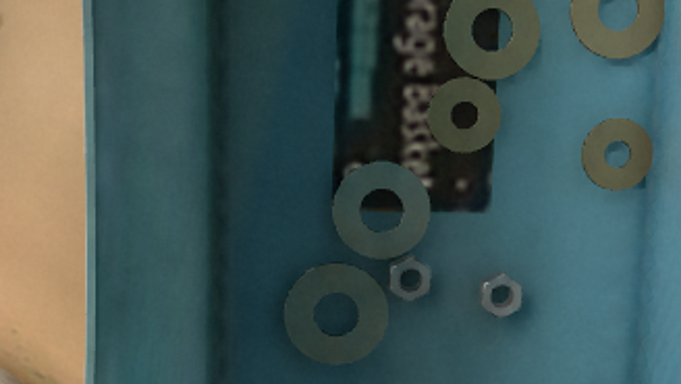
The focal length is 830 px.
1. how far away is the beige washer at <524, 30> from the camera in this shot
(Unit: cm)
19.6 centimetres.
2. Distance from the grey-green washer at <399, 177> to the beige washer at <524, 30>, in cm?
4.5 centimetres.
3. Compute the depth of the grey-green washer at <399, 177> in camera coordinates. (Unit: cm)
19.9 centimetres.
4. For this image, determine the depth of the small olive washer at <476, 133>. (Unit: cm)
19.8 centimetres.
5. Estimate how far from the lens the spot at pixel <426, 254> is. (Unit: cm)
20.3 centimetres.
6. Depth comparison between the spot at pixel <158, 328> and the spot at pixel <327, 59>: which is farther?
The spot at pixel <327, 59>.
